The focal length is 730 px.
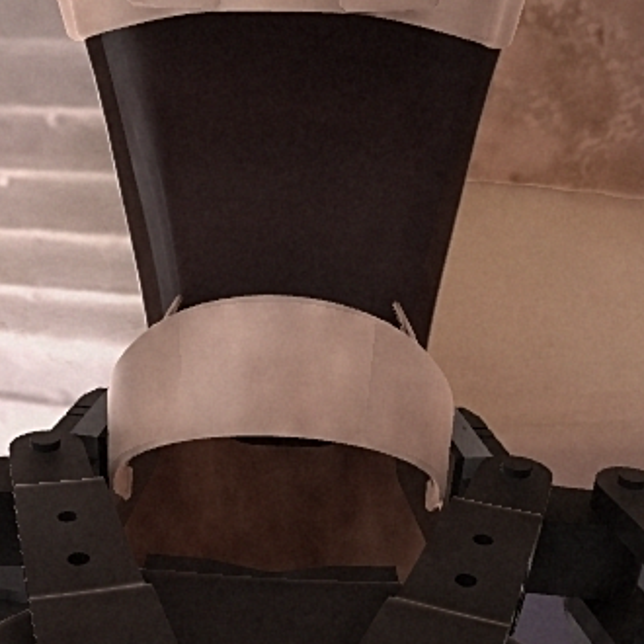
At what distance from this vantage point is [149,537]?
14.0 centimetres

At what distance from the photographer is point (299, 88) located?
0.131 meters

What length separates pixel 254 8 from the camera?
0.079 meters

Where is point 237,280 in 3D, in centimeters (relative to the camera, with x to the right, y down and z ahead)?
(-1.8, -0.9, 15.6)

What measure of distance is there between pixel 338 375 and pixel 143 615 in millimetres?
46

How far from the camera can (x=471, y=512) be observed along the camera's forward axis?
8.8cm

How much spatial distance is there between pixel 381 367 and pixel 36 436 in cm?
5.4

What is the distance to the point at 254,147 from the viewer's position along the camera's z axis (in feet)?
0.452

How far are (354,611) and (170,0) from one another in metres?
0.074

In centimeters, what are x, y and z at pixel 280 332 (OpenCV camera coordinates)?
(-0.6, 0.1, 9.7)

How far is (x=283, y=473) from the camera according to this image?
7.02 inches

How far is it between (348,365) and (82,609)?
0.164ft

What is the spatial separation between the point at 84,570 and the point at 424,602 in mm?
35

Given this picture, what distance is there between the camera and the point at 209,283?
15.6cm

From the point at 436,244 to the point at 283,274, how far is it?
3.3 cm

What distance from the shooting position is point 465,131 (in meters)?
0.138

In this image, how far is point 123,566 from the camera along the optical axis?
72 millimetres

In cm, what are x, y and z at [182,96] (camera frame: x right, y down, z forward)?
(-2.6, -4.2, 13.0)
